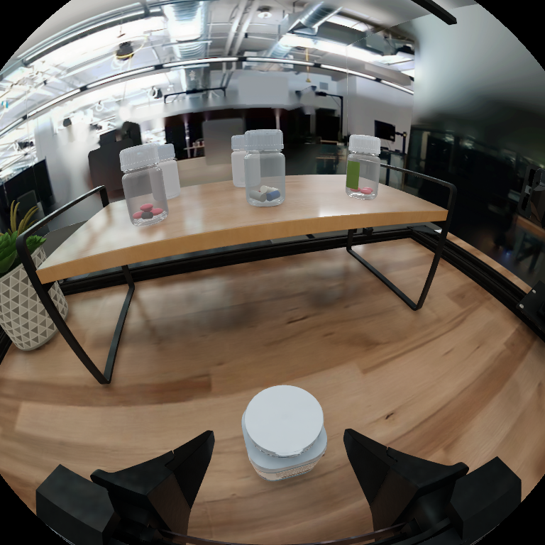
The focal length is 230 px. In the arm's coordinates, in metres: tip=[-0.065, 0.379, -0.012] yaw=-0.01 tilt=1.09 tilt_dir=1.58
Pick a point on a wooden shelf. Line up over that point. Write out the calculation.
Wooden shelf: at (233, 217)
Where the gripper would land: (279, 454)
Gap right in the picture ~ -0.030 m
Gap up in the picture ~ 0.116 m
Picture right, in the arm's axes = (cos(yaw), sin(yaw)) = (cos(-0.01), sin(-0.01)) = (1.000, -0.010)
Picture up, in the arm's axes = (-sin(yaw), cos(yaw)) = (0.010, 1.000)
Move = gap right * picture right + gap up * picture up = -0.030 * (1.000, -0.010) + 0.116 * (0.010, 1.000) = (-0.029, 0.116) m
New position = tip + move = (-0.065, 0.379) + (-0.029, 0.116) = (-0.094, 0.495) m
Length of the move = sqrt((-0.029)**2 + 0.116**2) = 0.120 m
Lined up before the move (within 0.02 m)? 0.120 >= 0.02, so no
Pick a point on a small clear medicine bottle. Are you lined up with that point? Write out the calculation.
Small clear medicine bottle: at (148, 187)
Where the gripper would land: (279, 454)
Gap right in the picture ~ -0.093 m
Gap up in the picture ~ 0.112 m
Picture right, in the arm's axes = (cos(yaw), sin(yaw)) = (cos(-0.01), sin(-0.01)) = (1.000, -0.010)
Picture up, in the arm's axes = (-sin(yaw), cos(yaw)) = (0.010, 1.000)
Move = gap right * picture right + gap up * picture up = -0.093 * (1.000, -0.010) + 0.112 * (0.010, 1.000) = (-0.092, 0.113) m
New position = tip + move = (-0.065, 0.379) + (-0.092, 0.113) = (-0.157, 0.492) m
Length of the move = sqrt((-0.092)**2 + 0.113**2) = 0.146 m
Lined up (within 0.02 m)? 0.146 >= 0.02, so no
